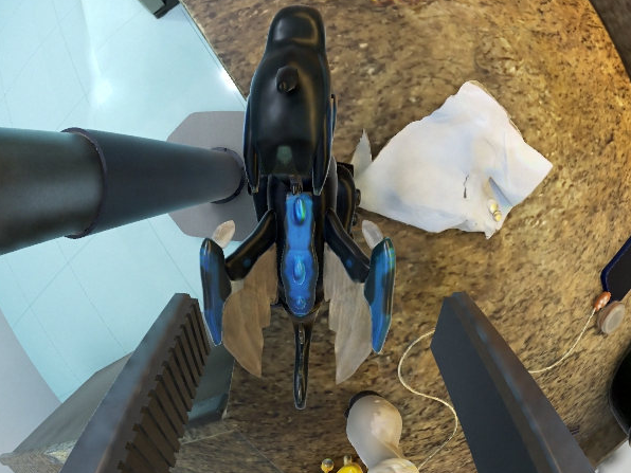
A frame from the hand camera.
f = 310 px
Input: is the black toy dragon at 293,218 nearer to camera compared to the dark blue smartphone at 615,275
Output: Yep.
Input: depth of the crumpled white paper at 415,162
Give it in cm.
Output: 28 cm.
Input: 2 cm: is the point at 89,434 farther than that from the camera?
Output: Yep.
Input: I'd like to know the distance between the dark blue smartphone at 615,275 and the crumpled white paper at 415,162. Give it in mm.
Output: 346 mm.
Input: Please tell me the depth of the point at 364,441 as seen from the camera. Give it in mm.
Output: 256 mm.
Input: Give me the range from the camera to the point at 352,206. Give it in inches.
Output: 9 in.
